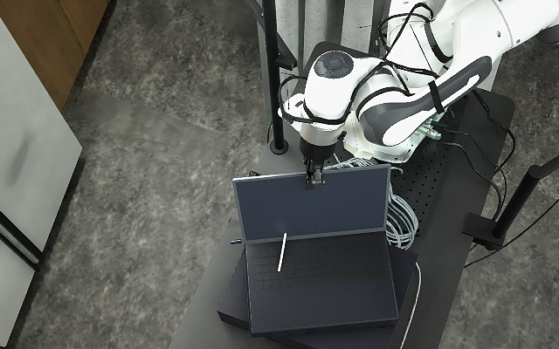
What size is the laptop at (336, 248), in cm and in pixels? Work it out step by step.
Actual size ~ 33.9 cm
Edge pixels: (244, 258), (387, 244)
Apparent size = sqrt((387 - 244)**2 + (258 - 244)**2) = 144 px
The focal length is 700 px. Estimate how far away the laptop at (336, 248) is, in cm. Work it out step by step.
Depth = focal length * actual size / apparent size = 700 * 33.9 / 144 = 164.8 cm
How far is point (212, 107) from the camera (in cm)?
313.3
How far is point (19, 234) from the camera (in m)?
2.531
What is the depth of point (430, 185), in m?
1.851
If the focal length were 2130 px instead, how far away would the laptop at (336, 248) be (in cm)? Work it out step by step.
Depth = focal length * actual size / apparent size = 2130 * 33.9 / 144 = 501.4 cm
